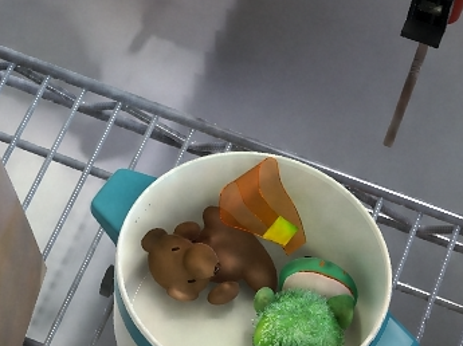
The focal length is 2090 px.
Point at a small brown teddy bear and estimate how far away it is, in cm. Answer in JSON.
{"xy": [211, 255], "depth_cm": 97.9}
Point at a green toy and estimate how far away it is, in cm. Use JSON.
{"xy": [314, 289], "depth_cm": 97.3}
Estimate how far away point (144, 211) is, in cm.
97.1
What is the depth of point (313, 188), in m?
0.983
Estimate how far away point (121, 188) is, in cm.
97.0
